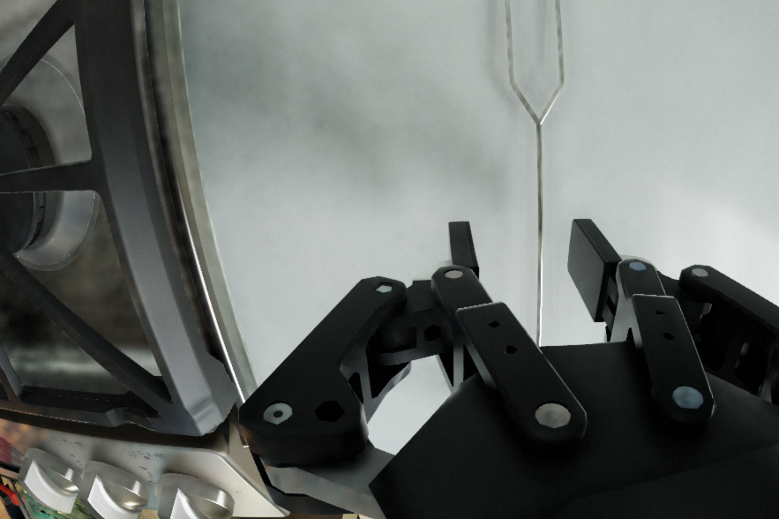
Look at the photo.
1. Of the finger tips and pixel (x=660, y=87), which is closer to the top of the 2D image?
pixel (x=660, y=87)
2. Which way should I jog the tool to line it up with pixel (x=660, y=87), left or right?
right
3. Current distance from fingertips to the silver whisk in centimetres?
4.8 cm
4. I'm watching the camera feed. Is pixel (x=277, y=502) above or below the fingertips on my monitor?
below
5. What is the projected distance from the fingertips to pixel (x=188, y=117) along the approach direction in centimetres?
2.9 cm
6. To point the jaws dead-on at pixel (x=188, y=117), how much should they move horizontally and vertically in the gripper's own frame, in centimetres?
left 13.7 cm, up 4.7 cm
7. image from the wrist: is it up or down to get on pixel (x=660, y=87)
up
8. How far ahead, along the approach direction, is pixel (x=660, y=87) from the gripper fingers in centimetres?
3.2 cm
